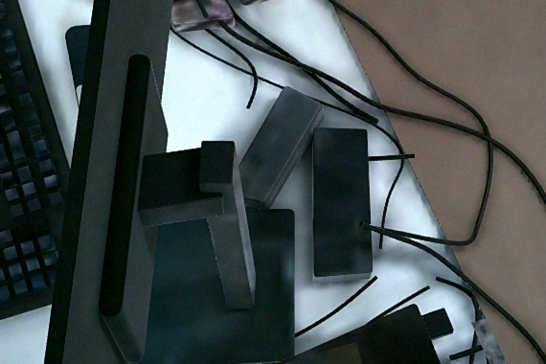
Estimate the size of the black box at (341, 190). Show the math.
Physical size ≈ 15.7 cm
Endpoints: (340, 128), (343, 280)
Size in pixels = √((343 − 340)² + (280 − 128)²) = 152 px
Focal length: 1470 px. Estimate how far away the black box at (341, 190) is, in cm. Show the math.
Distance = focal length × physical size / size in pixels = 1470 × 15.7 / 152 = 151.8 cm
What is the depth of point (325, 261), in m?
1.441
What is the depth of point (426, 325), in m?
1.409
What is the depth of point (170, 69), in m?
1.549
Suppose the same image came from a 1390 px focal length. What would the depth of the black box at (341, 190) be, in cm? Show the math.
Distance = focal length × physical size / size in pixels = 1390 × 15.7 / 152 = 143.6 cm
